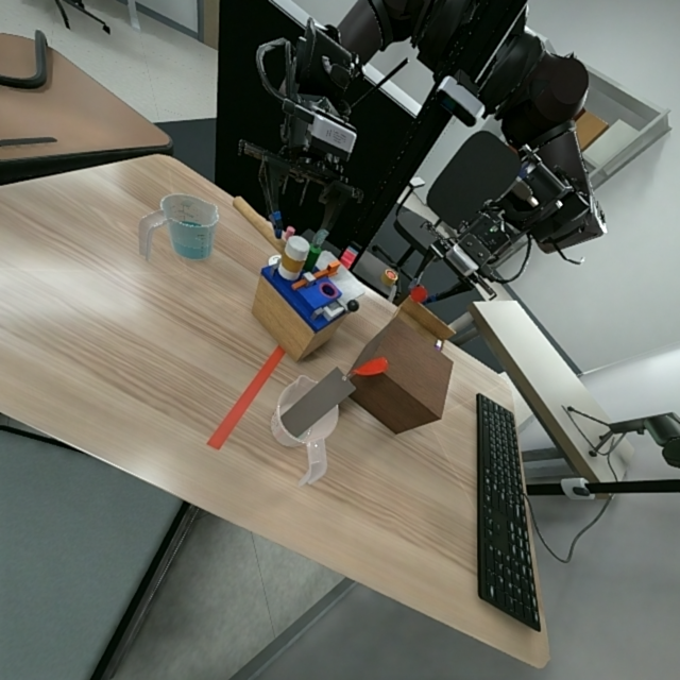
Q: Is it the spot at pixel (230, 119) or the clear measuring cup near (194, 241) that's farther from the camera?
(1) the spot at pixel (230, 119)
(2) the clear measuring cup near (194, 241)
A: (1) the spot at pixel (230, 119)
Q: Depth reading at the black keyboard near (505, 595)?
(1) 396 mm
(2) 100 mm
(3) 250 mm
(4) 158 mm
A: (1) 396 mm
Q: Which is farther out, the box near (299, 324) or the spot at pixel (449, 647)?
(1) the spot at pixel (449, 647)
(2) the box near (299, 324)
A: (1) the spot at pixel (449, 647)
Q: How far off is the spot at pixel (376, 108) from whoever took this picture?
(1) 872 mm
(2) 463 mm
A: (1) 872 mm
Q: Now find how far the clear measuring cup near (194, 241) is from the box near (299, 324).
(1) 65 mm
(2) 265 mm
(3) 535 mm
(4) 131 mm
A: (2) 265 mm
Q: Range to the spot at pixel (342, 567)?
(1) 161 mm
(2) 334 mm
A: (2) 334 mm
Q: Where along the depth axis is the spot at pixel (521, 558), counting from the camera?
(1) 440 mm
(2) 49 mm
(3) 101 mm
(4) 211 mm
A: (1) 440 mm
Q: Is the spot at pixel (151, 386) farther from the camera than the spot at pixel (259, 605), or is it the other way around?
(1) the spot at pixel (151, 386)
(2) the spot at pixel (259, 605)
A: (2) the spot at pixel (259, 605)
